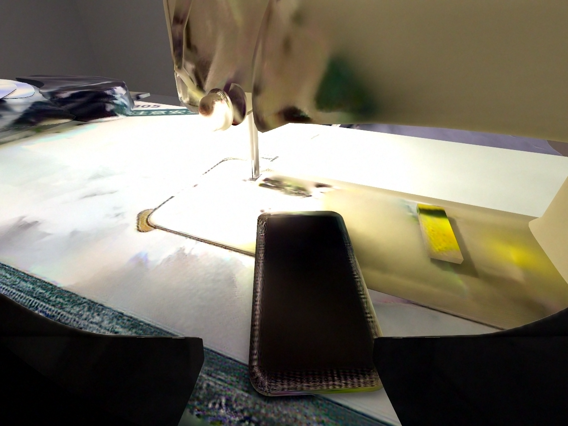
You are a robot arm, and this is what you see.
### Of the two, the sewing machine tension knob @ 216,102 and the surface at 390,28, which is closest to the camera?
surface at 390,28

### Where along the depth axis is the black phone @ 298,356, counting from the camera? Give it in centimeters. Number only.
15.0

### Find the depth of the surface at 3,408. Give it in centimeters. Number only.
1.2

### Which sits closer to the camera, the small yellow block @ 439,240 or the surface at 292,116, in this frame?
surface at 292,116

### What distance separates the surface at 60,299 from the camera? Give it in centimeters. Number only.
19.0

